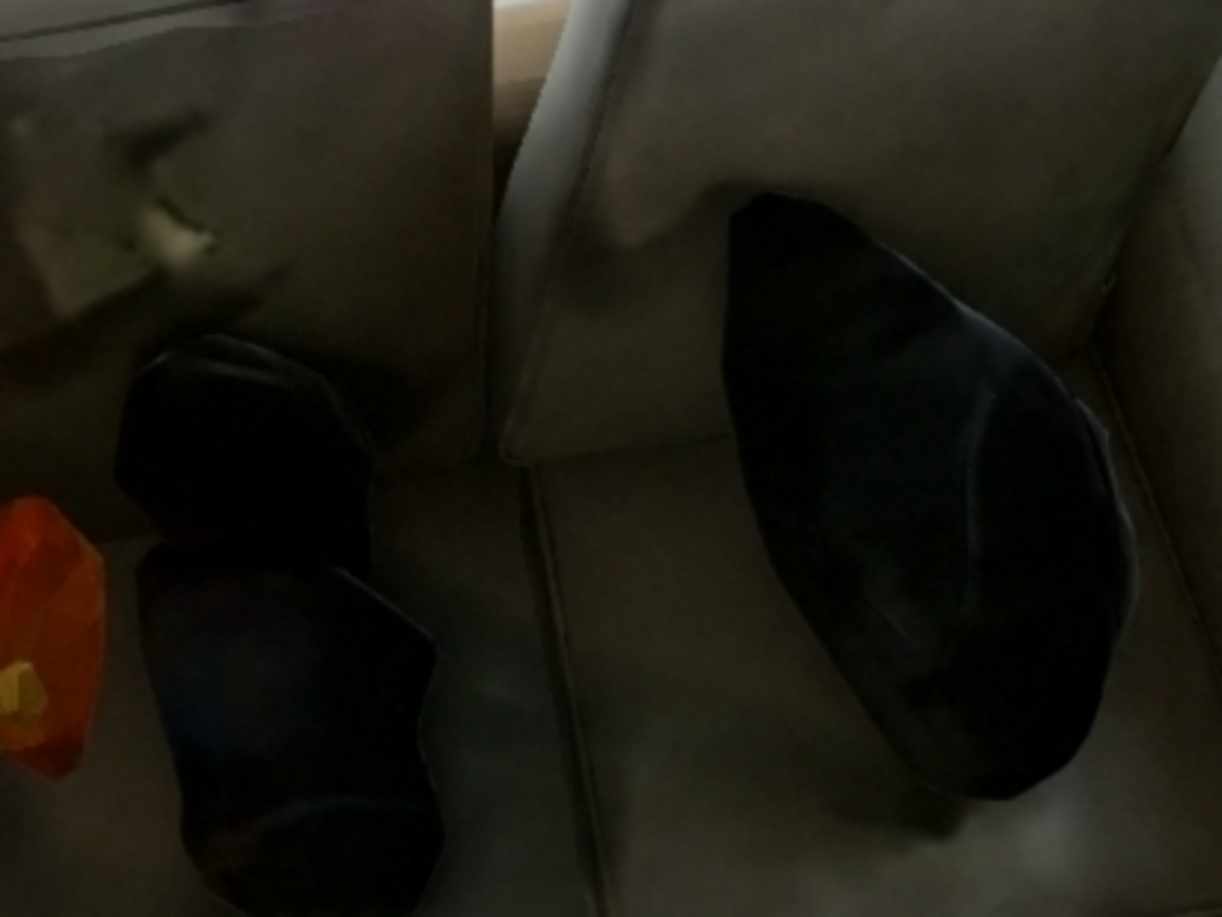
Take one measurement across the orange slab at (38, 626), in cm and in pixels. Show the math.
Physical size ≈ 17.5 cm
Edge pixels: (9, 758), (63, 517)
Size in pixels = √((63 - 9)² + (758 - 517)²) = 247 px
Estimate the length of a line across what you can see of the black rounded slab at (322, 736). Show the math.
Physical size ≈ 18.3 cm
Edge pixels: (168, 743), (418, 732)
Size in pixels = √((418 - 168)² + (743 - 732)²) = 250 px
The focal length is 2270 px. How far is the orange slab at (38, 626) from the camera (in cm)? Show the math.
Depth = focal length × physical size / size in pixels = 2270 × 17.5 / 247 = 160.8 cm
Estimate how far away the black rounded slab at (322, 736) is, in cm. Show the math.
Depth = focal length × physical size / size in pixels = 2270 × 18.3 / 250 = 166.2 cm
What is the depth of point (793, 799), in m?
1.702
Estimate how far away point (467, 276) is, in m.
1.782
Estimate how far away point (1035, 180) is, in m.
1.782
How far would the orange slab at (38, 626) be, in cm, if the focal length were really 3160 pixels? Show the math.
Depth = focal length × physical size / size in pixels = 3160 × 17.5 / 247 = 223.9 cm
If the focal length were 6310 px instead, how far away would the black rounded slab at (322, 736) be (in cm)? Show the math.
Depth = focal length × physical size / size in pixels = 6310 × 18.3 / 250 = 461.9 cm
